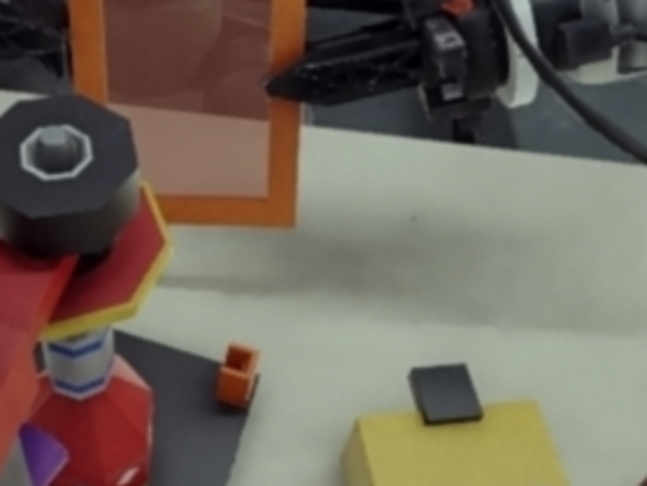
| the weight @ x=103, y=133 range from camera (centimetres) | 24 |
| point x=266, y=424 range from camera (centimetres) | 45 |
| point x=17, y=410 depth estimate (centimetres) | 22 |
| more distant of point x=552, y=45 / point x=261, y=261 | point x=261, y=261 |
